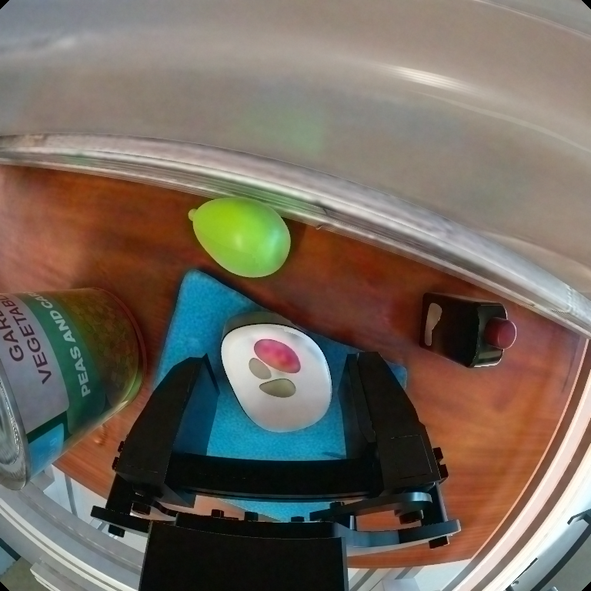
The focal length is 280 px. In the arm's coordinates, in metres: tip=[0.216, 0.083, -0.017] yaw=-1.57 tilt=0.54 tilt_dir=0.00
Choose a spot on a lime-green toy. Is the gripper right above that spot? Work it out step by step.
Lime-green toy: at (246, 240)
Where the gripper would land: (278, 367)
Offset right in the image ~ -0.009 m
Offset up in the image ~ 0.048 m
Image right, in the arm's axes = (cos(yaw), sin(yaw)) = (cos(-1.57), sin(-1.57)) = (0.001, -1.000)
Image up, in the arm's axes = (-sin(yaw), cos(yaw)) = (1.000, 0.001)
Move = offset right * image right + offset up * image up = -0.009 * (0.001, -1.000) + 0.048 * (1.000, 0.001) = (0.048, 0.009) m
New position = tip + move = (0.216, 0.083) + (0.048, 0.009) = (0.264, 0.092) m
Length of the move = sqrt(0.048**2 + 0.009**2) = 0.049 m
Lined up (within 0.02 m)? 0.049 >= 0.02, so no
